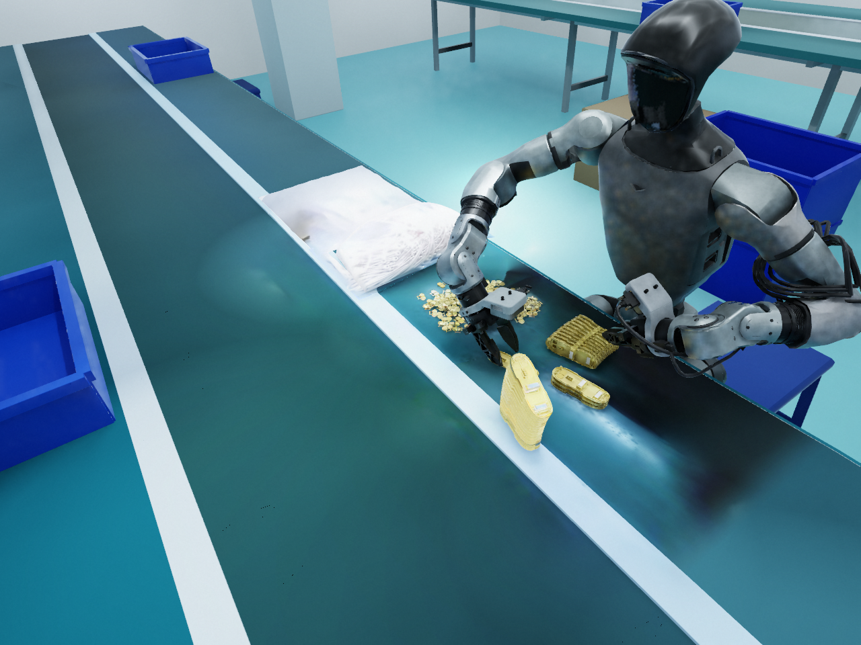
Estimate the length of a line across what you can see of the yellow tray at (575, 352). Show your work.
Real span ≈ 9.9 cm
Edges: (545, 340), (597, 364)
Apparent span = sqrt((597 - 545)^2 + (364 - 340)^2) = 57 px
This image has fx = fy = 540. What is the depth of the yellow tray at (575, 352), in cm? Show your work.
Distance from the camera = focal length * real span / apparent span = 540 * 9.9 / 57 = 93.8 cm
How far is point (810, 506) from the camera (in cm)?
69.7
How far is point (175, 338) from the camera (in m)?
1.043
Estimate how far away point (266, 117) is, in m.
2.072
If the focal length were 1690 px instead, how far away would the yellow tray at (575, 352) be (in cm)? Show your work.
Distance from the camera = focal length * real span / apparent span = 1690 * 9.9 / 57 = 293.5 cm
